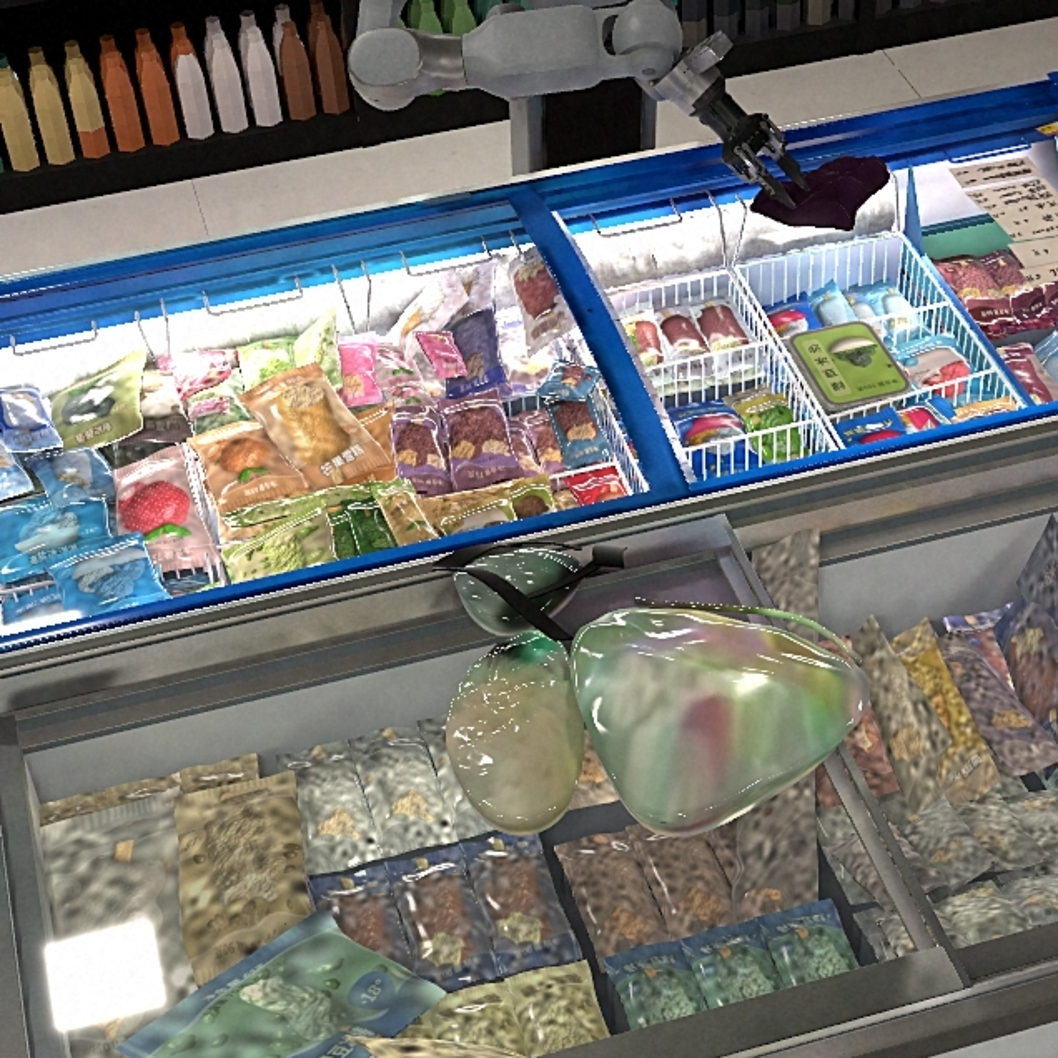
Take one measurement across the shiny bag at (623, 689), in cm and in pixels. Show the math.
Physical size ≈ 43.4 cm
Edge pixels: (459, 686), (870, 694)
Apparent size = sqrt((870 - 459)^2 + (694 - 686)^2) = 411 px
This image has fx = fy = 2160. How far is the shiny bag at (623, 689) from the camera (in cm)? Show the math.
Depth = focal length * physical size / apparent size = 2160 * 43.4 / 411 = 228.1 cm
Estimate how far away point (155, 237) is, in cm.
450.6
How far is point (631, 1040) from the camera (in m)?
2.003
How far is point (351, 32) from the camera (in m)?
4.546
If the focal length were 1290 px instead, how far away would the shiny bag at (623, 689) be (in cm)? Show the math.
Depth = focal length * physical size / apparent size = 1290 * 43.4 / 411 = 136.2 cm
